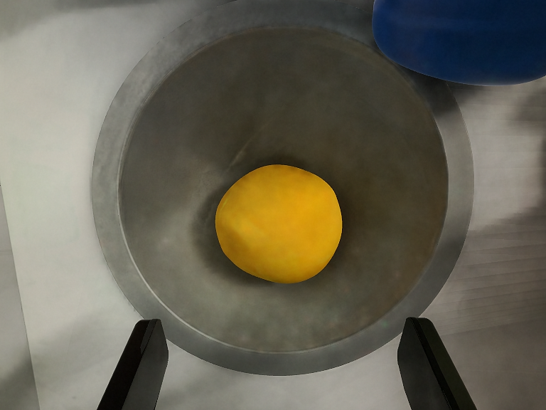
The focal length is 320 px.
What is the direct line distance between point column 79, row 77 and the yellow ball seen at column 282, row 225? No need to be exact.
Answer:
~4 inches
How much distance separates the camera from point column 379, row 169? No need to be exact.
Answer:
7 inches or so.
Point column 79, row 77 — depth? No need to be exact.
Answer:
Point column 79, row 77 sits about 5 inches away.
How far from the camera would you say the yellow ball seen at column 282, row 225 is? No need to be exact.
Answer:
Estimated at 6 inches.
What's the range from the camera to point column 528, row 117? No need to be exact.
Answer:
The camera is 5 inches from point column 528, row 117.
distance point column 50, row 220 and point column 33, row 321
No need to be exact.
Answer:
They're about 2 inches apart.
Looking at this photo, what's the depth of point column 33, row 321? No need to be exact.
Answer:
I'd estimate 6 inches.
